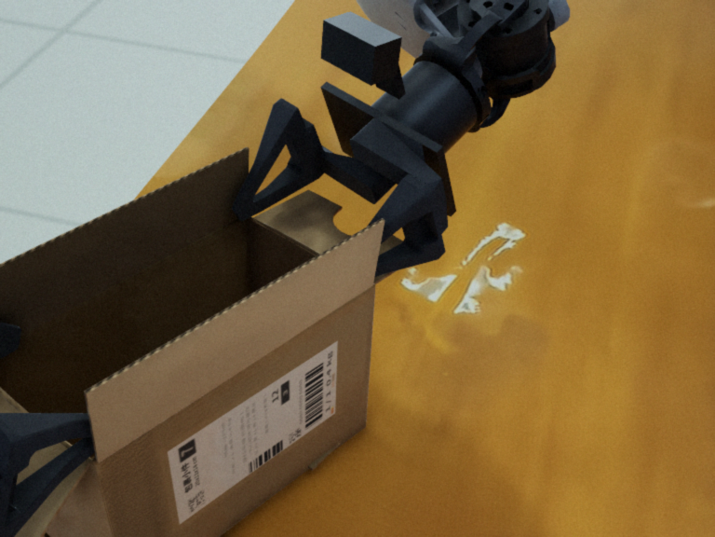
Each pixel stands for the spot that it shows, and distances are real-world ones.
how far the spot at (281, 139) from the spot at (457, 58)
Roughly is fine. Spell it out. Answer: twelve centimetres
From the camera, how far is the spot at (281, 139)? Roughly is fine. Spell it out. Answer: sixty centimetres
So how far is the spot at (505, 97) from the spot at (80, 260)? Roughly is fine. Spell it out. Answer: thirty-one centimetres
